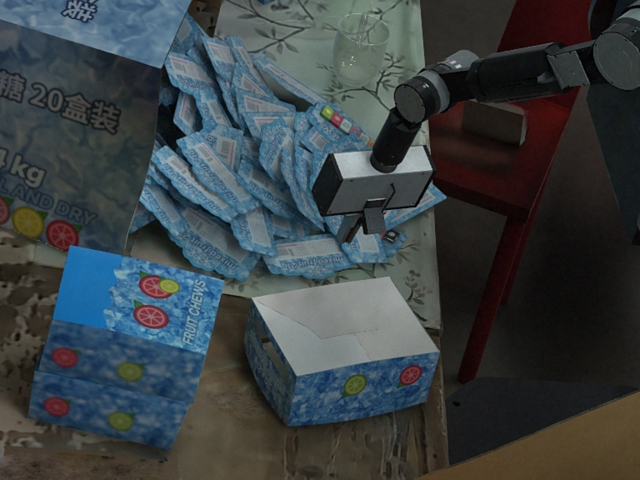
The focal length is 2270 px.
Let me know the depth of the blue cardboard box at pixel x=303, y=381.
About 2.97 meters.
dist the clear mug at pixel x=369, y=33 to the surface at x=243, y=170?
About 0.46 meters.
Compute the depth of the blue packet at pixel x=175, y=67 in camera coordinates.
About 3.33 meters.
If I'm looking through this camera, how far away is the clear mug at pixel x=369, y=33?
About 3.65 meters.
